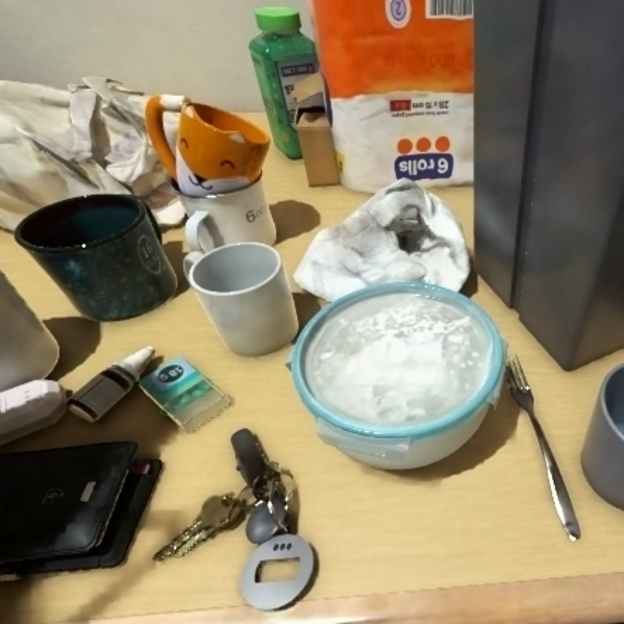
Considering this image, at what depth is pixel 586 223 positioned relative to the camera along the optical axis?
0.277 m

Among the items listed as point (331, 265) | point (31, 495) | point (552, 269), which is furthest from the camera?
point (331, 265)

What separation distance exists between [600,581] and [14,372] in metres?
0.494

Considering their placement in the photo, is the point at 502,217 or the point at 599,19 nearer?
the point at 599,19

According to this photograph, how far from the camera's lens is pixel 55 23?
39.32 inches

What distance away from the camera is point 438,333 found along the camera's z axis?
35.0 cm

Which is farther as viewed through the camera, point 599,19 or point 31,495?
point 31,495

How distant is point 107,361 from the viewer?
0.521 metres

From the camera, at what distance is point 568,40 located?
0.247 m

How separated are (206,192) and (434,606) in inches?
17.98

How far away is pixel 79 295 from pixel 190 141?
7.21 inches

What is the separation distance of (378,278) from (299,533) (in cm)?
24.4

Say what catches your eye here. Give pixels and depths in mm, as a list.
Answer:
- black wallet (28, 514): 378 mm
- dark grey bin (614, 133): 228 mm
- orange mug (214, 157): 527 mm

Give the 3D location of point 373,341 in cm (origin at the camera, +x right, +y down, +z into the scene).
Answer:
(6.0, 2.5, 35.9)

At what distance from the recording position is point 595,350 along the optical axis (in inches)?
14.03

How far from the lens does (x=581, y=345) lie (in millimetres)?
344

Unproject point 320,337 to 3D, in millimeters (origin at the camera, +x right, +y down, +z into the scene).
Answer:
(21, 22, 376)

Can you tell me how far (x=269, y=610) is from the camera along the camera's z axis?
309 mm
